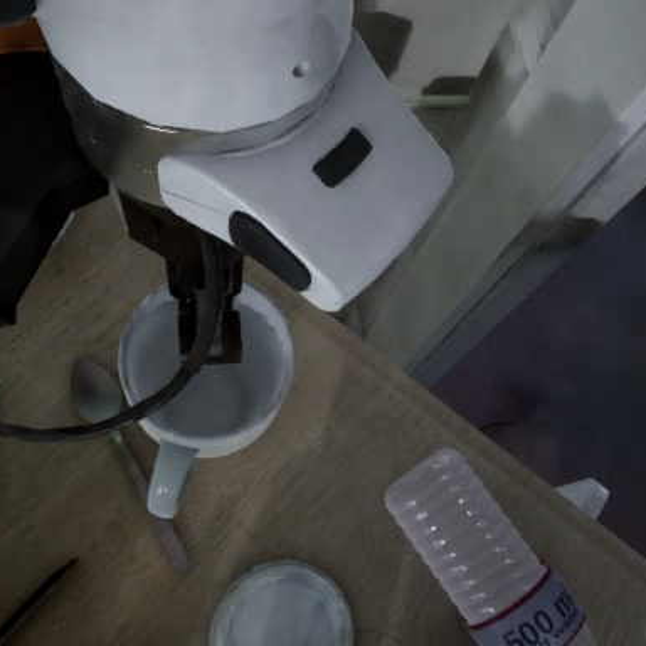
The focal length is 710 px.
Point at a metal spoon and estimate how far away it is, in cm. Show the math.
Location: (88, 396)
Edges: (72, 397), (112, 377)
Span in pixels = √((112 - 72)² + (397 - 377)²) = 45 px
True span ≈ 2.8 cm
Distance = focal length · true span / span in pixels = 710 · 2.8 / 45 = 44.2 cm
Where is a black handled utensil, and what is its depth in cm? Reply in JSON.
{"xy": [46, 587], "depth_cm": 39.7}
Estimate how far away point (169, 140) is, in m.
0.193
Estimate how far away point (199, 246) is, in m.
0.266
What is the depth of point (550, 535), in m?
0.490
